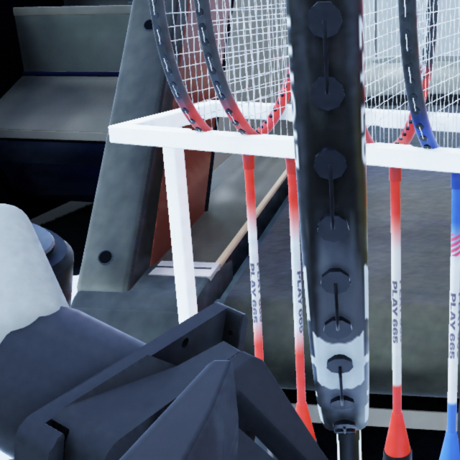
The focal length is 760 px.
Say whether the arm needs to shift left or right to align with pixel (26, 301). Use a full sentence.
Relative to my fingers, pixel (26, 301) is on my left.

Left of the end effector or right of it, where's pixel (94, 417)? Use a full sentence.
Relative to the gripper, pixel (94, 417) is on the left.

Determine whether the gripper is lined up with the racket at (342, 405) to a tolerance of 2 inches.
yes

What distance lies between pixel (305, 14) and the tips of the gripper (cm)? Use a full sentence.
The gap between the jaw tips and pixel (305, 14) is about 5.4 centimetres.

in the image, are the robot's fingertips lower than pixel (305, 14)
Yes.

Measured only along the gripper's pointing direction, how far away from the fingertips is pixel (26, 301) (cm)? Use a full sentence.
In the pointing direction, the distance still to close between the jaws and pixel (26, 301) is 13.7 centimetres.

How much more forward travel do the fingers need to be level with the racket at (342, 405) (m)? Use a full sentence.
The gripper's remaining advance to be level with the racket at (342, 405) is 0.021 metres.

